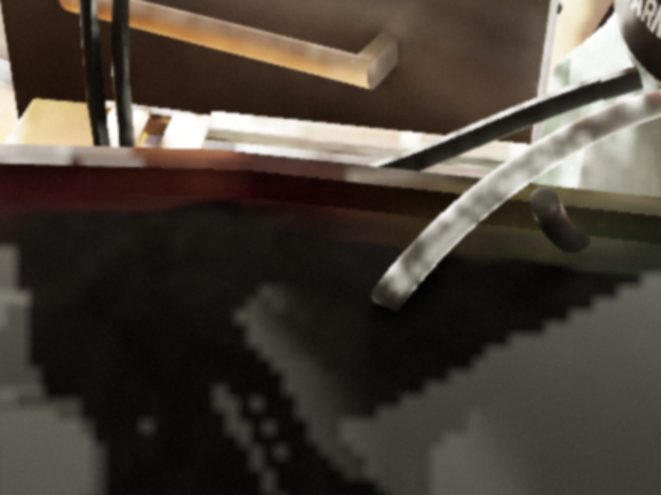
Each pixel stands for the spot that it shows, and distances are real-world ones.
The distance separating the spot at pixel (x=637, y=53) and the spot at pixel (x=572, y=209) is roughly 12.0 cm.
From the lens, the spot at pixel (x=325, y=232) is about 25.2 cm away.
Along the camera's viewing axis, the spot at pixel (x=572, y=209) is 25.3 cm out.
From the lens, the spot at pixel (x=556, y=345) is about 22.5 cm away.
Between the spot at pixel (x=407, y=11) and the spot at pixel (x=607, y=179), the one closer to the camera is the spot at pixel (x=607, y=179).
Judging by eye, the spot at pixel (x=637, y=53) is 35.6 cm from the camera.
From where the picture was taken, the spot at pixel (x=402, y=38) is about 58.8 cm away.
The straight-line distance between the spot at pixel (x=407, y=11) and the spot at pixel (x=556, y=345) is 37.6 cm.
